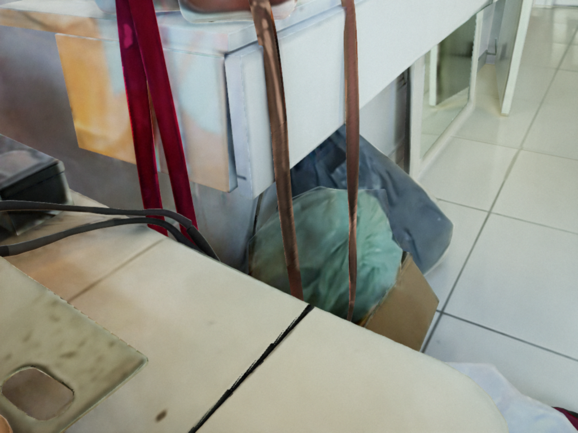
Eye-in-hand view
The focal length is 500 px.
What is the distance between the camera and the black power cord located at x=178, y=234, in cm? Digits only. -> 37.0
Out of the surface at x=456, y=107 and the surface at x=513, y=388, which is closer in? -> surface at x=513, y=388
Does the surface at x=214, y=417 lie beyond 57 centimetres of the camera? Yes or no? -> no
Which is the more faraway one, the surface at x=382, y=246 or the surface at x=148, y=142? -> surface at x=382, y=246
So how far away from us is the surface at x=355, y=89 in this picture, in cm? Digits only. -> 50.9
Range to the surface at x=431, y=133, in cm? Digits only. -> 173.0
